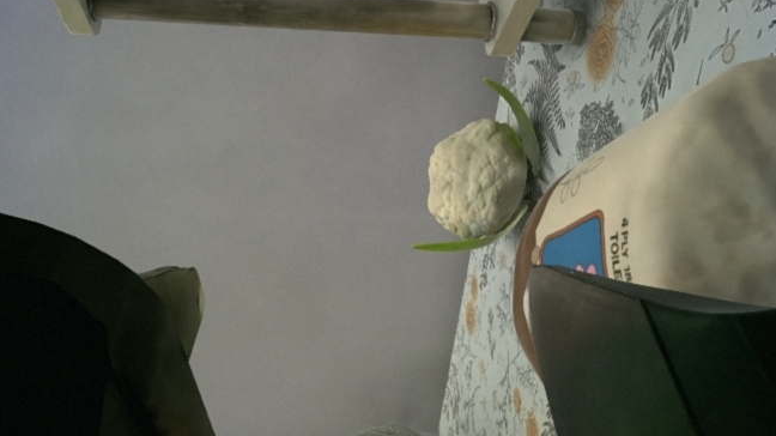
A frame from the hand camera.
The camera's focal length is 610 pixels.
### can u tell if the white cauliflower at (492, 181) is left or right of gripper
Answer in a sentence.
That's right.

### How far away along the pointing direction is the white cauliflower at (492, 181) from the gripper fingertips in m? Roughly is fine. Tell me briefly.
Estimated 0.29 metres.

